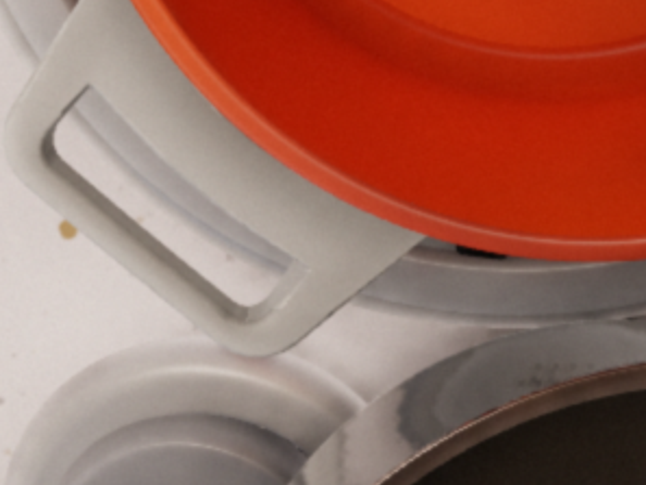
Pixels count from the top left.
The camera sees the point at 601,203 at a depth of 0.142m.
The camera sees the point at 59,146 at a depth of 0.198m.
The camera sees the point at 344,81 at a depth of 0.155m.
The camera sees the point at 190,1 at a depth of 0.137m.
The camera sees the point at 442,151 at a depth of 0.149m.
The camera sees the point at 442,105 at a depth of 0.161m.
